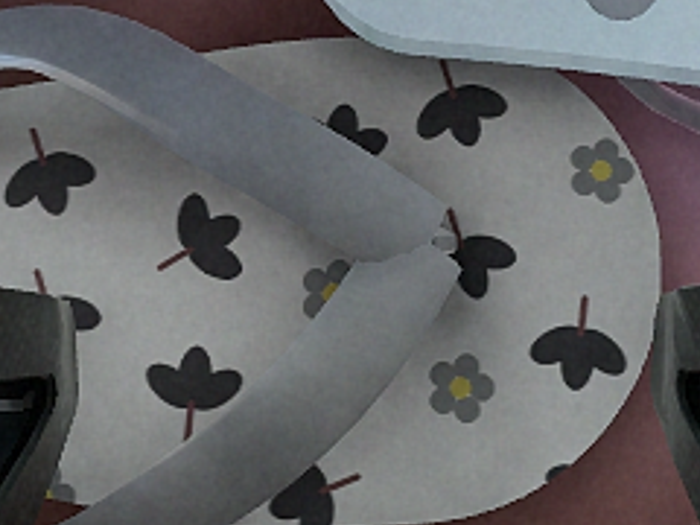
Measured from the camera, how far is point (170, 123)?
0.114 m

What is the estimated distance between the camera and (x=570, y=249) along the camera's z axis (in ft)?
0.474

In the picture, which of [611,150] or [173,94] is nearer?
[173,94]

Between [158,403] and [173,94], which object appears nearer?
[173,94]

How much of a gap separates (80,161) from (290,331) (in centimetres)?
5.5

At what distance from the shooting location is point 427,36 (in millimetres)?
125

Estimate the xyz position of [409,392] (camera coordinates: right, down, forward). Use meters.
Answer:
(0.012, 0.025, 0.147)

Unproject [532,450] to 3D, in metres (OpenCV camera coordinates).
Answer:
(0.036, 0.037, 0.147)

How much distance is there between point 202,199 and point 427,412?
62 millimetres

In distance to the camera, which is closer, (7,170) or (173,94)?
(173,94)

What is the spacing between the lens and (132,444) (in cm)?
14.9

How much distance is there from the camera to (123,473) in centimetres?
14.9

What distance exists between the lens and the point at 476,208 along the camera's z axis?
0.475 ft

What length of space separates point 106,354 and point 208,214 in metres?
0.035

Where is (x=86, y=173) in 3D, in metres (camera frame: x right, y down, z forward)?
(-0.054, -0.019, 0.146)

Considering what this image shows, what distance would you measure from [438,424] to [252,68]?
81mm

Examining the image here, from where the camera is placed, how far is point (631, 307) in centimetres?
14.5

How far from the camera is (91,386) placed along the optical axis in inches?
5.85

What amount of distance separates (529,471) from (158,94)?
101mm

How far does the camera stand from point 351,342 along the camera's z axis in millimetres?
120
